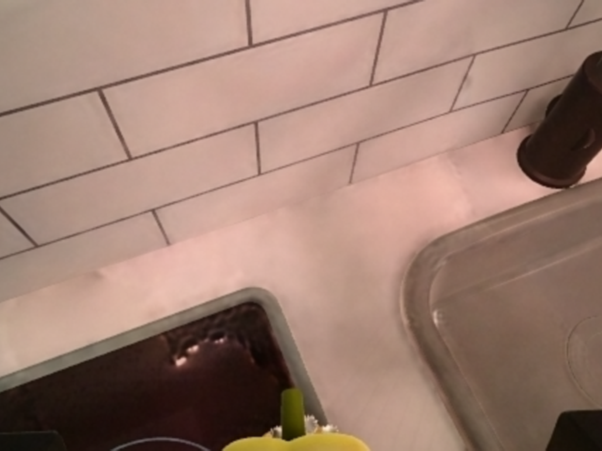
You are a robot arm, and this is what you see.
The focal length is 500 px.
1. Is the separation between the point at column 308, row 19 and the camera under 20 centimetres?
yes
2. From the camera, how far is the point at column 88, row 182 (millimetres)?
186 millimetres
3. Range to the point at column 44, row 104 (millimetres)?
149 millimetres
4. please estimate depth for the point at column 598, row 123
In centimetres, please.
23.2 centimetres
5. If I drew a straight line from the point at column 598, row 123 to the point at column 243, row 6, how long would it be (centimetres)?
17.6 centimetres
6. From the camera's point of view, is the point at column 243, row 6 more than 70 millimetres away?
yes
